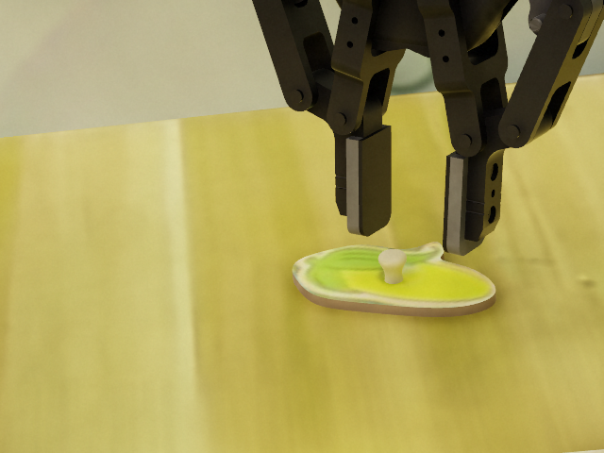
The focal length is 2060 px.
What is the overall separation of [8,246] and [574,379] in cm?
25.5

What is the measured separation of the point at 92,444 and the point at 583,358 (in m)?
0.176

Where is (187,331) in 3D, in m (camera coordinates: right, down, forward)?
(-0.043, 0.039, 0.770)

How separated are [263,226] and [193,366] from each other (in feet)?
0.365

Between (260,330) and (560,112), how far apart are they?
14.0 cm

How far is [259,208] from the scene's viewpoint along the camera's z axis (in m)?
0.858

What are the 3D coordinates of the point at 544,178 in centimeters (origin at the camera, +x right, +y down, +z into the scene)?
(10.1, -2.0, 86.1)

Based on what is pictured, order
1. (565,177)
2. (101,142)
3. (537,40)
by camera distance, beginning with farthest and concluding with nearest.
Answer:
(101,142)
(565,177)
(537,40)

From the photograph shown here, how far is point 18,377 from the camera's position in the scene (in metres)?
0.750

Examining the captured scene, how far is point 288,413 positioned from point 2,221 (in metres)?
0.207

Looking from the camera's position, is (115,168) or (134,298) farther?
(115,168)

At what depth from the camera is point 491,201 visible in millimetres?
728

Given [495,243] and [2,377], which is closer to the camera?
[2,377]

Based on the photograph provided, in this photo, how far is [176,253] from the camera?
82.8cm

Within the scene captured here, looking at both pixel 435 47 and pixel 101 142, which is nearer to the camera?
pixel 435 47

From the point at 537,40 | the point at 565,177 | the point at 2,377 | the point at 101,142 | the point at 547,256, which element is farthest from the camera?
the point at 101,142

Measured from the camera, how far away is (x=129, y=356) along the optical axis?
0.757 metres

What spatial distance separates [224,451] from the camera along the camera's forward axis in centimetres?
69.5

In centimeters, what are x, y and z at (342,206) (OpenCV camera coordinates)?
(1.5, -0.7, 75.4)

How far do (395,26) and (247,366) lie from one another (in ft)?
0.439

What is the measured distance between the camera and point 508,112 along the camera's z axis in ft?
2.302

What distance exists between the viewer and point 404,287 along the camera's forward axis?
778mm

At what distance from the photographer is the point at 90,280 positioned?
2.667ft
